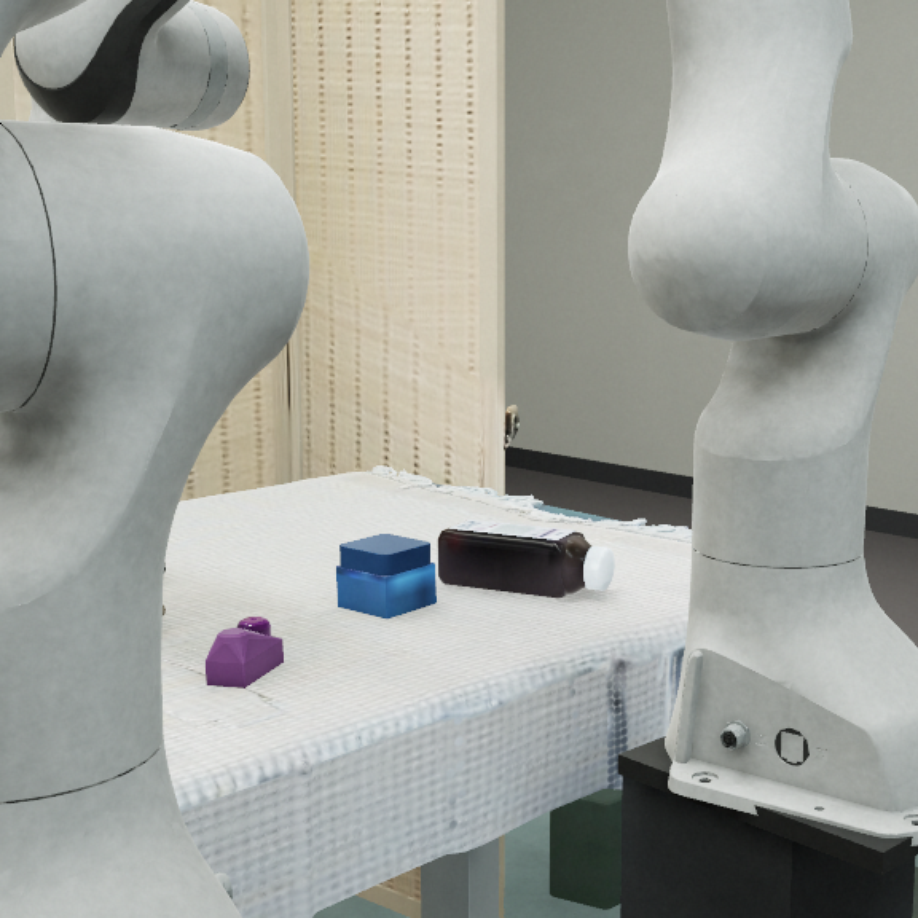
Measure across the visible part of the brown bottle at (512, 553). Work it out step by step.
Physical size ≈ 6.7 cm
Edge pixels: (509, 592), (516, 524)
Size in the image = √((516 − 509)² + (592 − 524)²) = 68 px
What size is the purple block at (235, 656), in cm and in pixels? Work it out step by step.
Physical size ≈ 6.1 cm
Edge pixels: (205, 677), (271, 634)
Size in the image = √((271 − 205)² + (677 − 634)²) = 79 px
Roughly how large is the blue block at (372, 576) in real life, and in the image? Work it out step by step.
Physical size ≈ 8.7 cm
Edge pixels: (336, 576), (435, 576)
Size in the image = 435 − 336 = 99 px
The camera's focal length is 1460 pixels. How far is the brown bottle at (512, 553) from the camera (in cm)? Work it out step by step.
Distance = focal length × physical size / size in the image = 1460 × 6.7 / 68 = 143.9 cm
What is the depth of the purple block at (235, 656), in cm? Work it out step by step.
Distance = focal length × physical size / size in the image = 1460 × 6.1 / 79 = 112.7 cm
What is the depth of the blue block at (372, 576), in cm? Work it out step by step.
Distance = focal length × physical size / size in the image = 1460 × 8.7 / 99 = 128.3 cm
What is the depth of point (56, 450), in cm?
55.5
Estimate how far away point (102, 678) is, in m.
0.551
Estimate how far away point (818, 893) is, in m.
0.902
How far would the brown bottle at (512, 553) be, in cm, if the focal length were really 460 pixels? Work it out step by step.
Distance = focal length × physical size / size in the image = 460 × 6.7 / 68 = 45.3 cm
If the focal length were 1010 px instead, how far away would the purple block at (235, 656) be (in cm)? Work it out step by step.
Distance = focal length × physical size / size in the image = 1010 × 6.1 / 79 = 78.0 cm
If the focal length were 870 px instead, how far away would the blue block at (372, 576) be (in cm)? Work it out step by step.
Distance = focal length × physical size / size in the image = 870 × 8.7 / 99 = 76.5 cm
